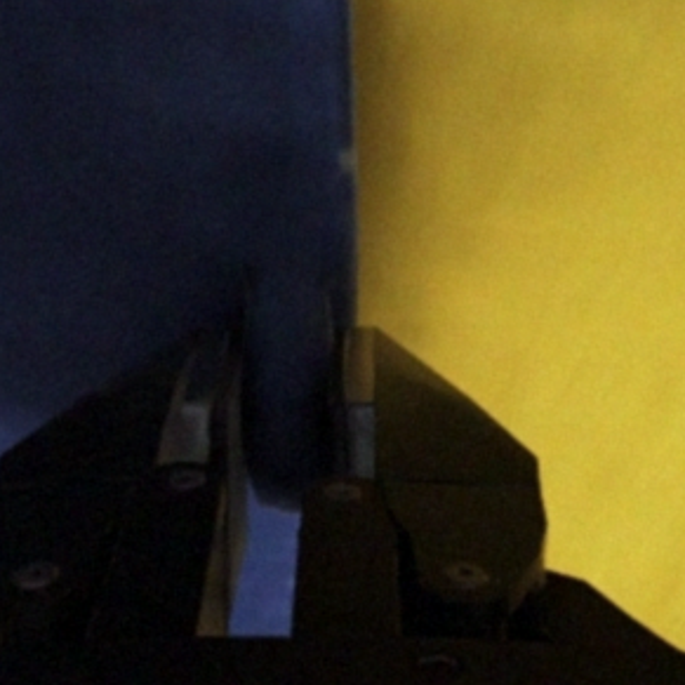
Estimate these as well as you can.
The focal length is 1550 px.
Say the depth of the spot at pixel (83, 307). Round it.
About 17cm
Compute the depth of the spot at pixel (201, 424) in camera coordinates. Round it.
About 15cm
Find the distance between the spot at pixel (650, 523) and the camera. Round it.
About 22cm
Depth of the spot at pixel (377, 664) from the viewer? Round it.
About 8cm
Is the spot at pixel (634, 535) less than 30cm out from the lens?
Yes
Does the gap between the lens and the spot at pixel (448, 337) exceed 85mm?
Yes
